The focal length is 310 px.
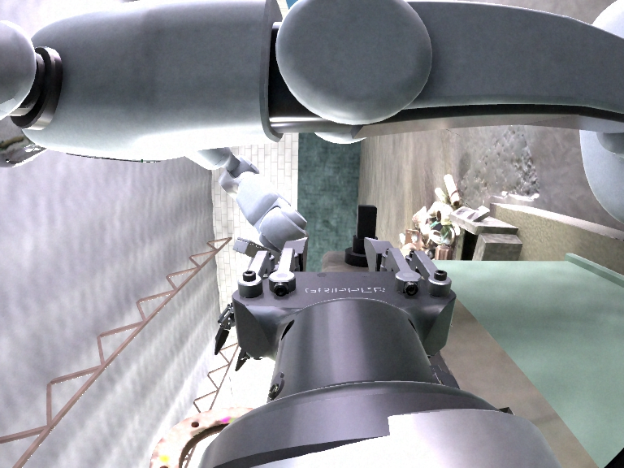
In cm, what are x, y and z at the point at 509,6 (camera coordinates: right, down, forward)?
(21.9, -25.2, 23.0)

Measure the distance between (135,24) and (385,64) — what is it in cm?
27.2

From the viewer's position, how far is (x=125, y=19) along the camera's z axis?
0.245 m

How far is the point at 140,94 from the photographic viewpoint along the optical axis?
0.893 feet

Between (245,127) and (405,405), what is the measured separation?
1.041 feet

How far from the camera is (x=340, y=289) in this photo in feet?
0.414

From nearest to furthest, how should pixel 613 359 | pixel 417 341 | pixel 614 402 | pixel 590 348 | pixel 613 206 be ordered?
pixel 417 341, pixel 614 402, pixel 613 359, pixel 590 348, pixel 613 206

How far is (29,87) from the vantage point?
0.642ft

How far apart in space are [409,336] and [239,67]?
295 mm

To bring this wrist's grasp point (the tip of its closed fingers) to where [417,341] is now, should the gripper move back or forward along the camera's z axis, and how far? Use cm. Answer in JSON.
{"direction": "back", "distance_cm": 15.4}

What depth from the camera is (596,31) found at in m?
0.218

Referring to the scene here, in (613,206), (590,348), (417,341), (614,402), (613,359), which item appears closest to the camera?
(417,341)

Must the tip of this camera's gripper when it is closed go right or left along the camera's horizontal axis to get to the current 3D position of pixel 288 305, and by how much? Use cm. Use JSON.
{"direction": "left", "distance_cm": 2.7}

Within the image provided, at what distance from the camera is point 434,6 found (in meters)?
0.238

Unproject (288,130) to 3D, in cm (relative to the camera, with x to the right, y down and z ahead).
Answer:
(-2.8, -12.7, 36.6)

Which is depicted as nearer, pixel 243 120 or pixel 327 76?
pixel 327 76

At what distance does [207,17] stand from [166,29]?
4.8 cm

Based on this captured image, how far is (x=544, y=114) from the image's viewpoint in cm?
28.2

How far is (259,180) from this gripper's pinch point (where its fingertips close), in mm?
539

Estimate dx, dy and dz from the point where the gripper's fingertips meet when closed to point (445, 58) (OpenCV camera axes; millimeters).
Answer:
(112, -176, 15)

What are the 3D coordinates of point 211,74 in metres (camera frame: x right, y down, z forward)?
(-0.102, -0.163, 0.277)

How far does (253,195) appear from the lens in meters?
0.716

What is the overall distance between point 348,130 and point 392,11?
0.545 feet

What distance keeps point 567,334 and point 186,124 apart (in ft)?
1.785

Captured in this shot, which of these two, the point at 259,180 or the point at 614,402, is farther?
the point at 259,180

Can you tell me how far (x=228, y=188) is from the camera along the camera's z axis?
851mm
